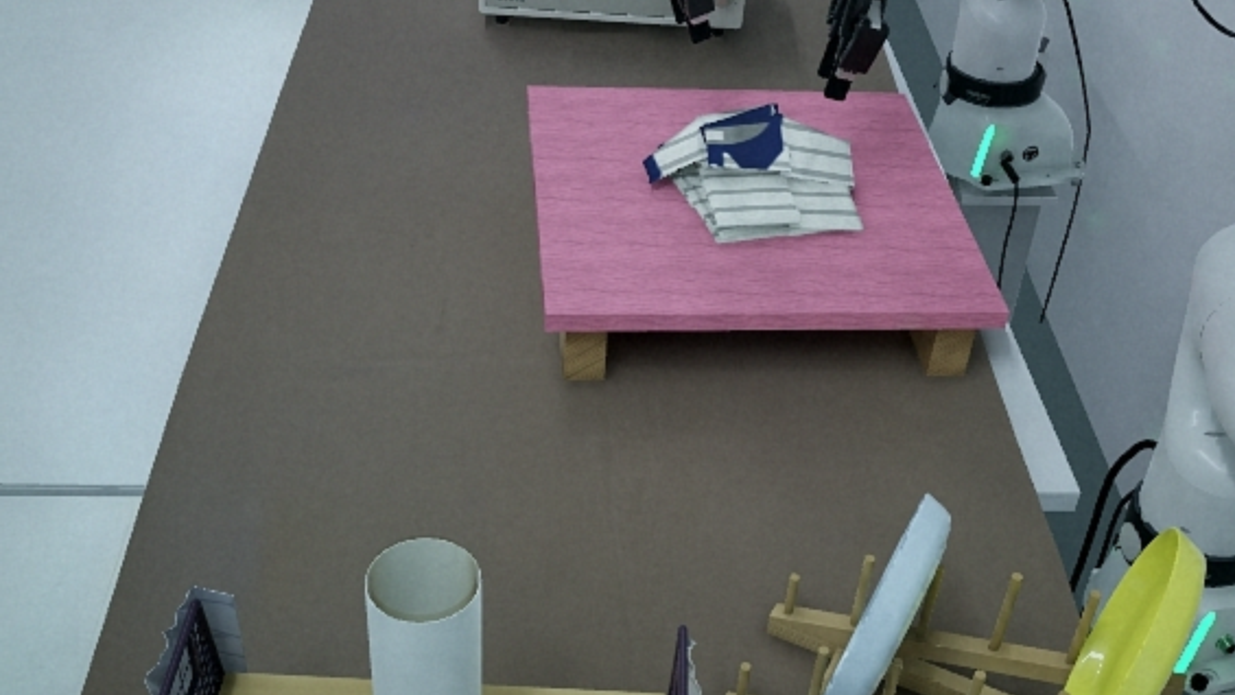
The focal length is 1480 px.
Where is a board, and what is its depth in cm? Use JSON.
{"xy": [589, 184], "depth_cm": 154.5}
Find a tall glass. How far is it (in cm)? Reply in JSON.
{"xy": [436, 591], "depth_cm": 85.6}
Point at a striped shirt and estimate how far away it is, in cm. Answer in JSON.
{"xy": [801, 165], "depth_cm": 153.8}
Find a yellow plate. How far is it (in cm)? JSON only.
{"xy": [1124, 656], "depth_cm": 106.8}
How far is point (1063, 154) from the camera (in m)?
2.005
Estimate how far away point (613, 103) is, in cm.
168.3
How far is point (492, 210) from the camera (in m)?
1.664
